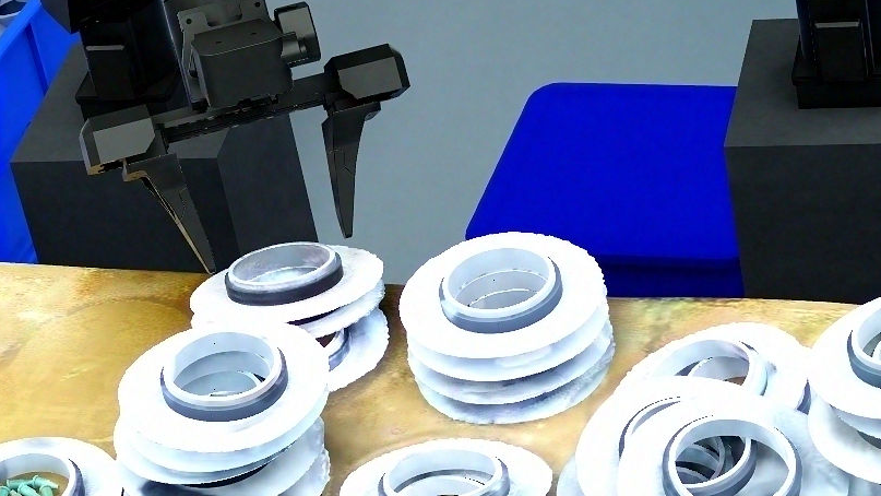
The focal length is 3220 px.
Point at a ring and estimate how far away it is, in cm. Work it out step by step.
Pixel: (512, 480)
Edge pixels: (359, 467), (549, 467)
Span in the image = 549 - 359 = 190 px
Actual span: about 10.2 cm
Depth = focal length * actual span / span in the image = 3220 * 10.2 / 190 = 172.9 cm
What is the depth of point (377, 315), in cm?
183.2
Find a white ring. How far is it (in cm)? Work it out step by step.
Pixel: (331, 282)
Edge pixels: (190, 298), (383, 266)
Span in the image = sqrt((383 - 190)^2 + (298 - 266)^2) = 196 px
Actual span: about 11.2 cm
Depth = focal length * actual span / span in the image = 3220 * 11.2 / 196 = 184.0 cm
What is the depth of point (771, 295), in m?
1.974
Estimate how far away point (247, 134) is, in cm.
207.3
